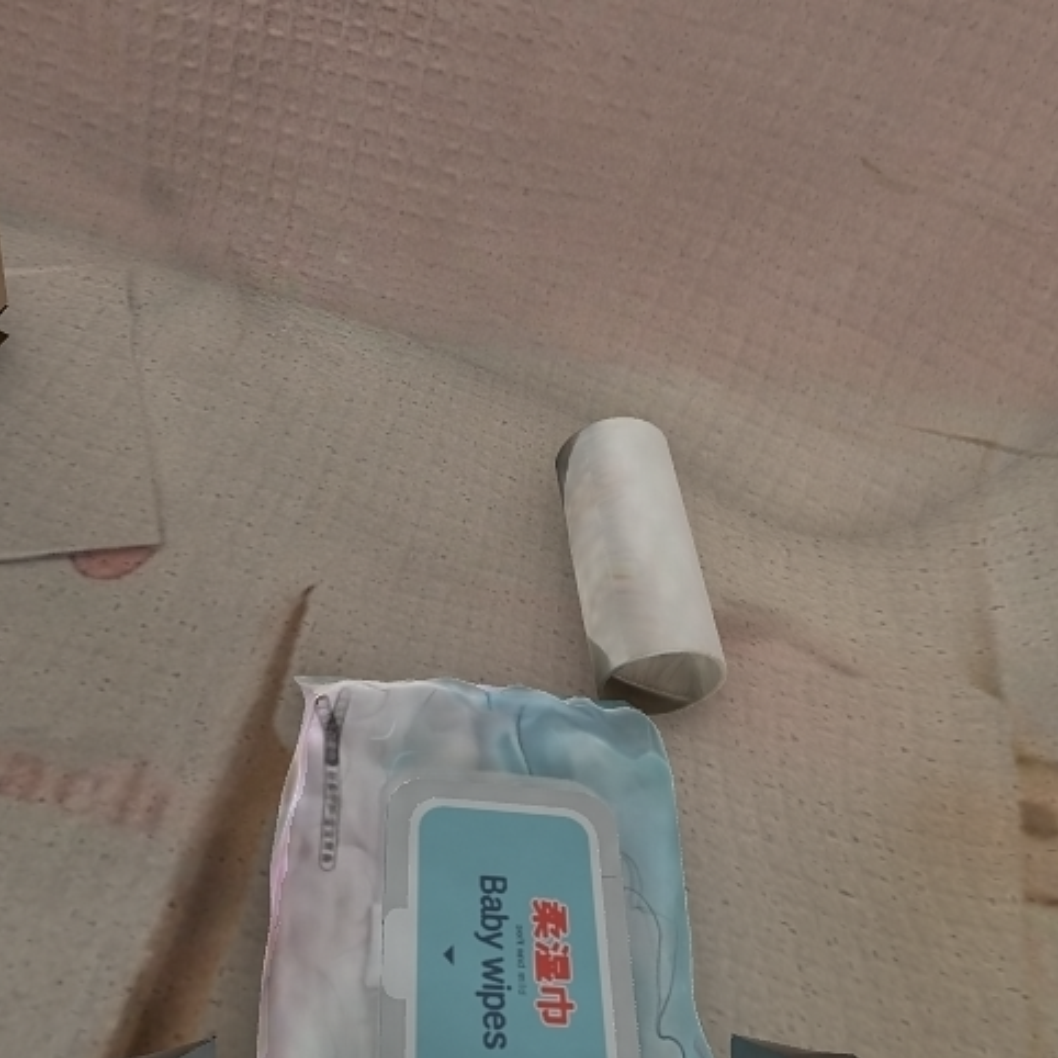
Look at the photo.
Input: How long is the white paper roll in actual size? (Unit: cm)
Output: 10.6 cm
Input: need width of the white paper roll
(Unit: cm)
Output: 4.0 cm
